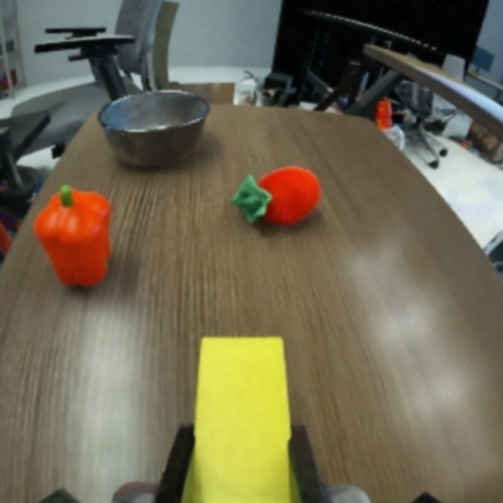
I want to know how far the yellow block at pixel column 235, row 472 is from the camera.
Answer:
~7 cm
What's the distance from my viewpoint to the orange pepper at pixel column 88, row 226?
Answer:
~15 cm
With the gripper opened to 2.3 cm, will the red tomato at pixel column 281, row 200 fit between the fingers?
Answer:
no
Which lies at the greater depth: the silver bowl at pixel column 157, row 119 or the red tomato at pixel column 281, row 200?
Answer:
the silver bowl
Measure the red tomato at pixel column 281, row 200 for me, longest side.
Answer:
~6 cm
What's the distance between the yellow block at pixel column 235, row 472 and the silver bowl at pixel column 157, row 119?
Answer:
~37 cm
